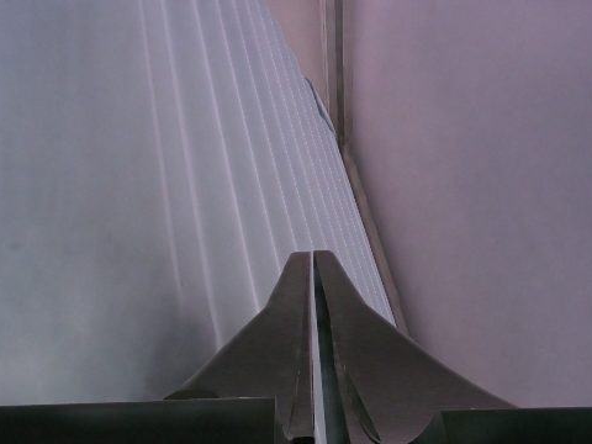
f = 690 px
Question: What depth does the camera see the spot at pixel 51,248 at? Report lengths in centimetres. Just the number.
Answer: 11.5

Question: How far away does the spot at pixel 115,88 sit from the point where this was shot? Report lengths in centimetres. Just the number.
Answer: 14.6

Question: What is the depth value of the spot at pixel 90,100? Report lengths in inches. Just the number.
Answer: 5.5

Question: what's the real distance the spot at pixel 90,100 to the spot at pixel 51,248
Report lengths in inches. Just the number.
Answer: 1.5

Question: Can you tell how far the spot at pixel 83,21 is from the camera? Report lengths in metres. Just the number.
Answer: 0.153

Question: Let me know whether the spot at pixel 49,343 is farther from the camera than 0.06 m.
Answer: Yes.

